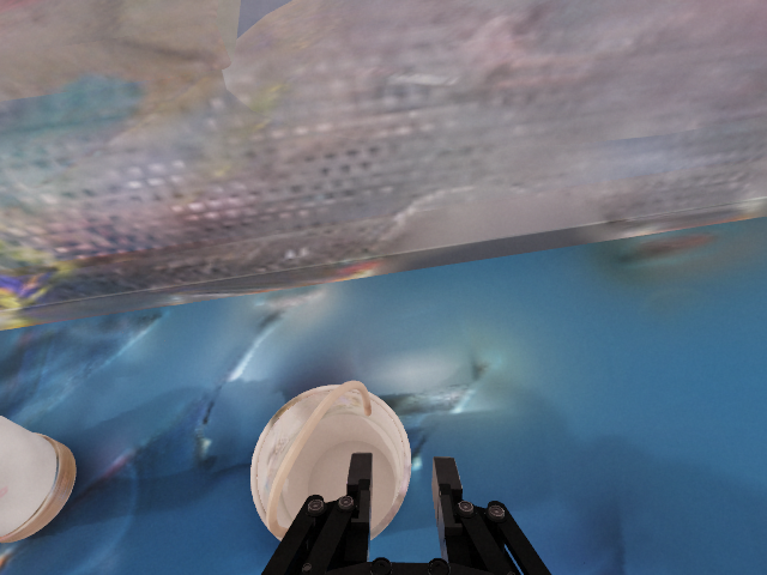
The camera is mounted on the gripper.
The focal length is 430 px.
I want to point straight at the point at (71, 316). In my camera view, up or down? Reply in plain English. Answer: Up in the wrist-cam view.
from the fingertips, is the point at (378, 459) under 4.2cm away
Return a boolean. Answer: false
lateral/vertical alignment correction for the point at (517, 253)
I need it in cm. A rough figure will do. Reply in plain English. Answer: 9cm right and 6cm up to line up with the point at (517, 253).
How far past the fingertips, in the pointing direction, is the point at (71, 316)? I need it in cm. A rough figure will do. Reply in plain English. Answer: Looks like 14cm.
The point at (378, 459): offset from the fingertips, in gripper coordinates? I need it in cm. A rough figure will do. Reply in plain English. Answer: Measured from the fingertips in the gripper frame, the point at (378, 459) lies 1cm left, 4cm down and 6cm forward.
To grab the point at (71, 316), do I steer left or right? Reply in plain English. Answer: Left!
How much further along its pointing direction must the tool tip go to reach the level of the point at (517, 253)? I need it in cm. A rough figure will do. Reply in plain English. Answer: The point at (517, 253) is 16cm ahead.
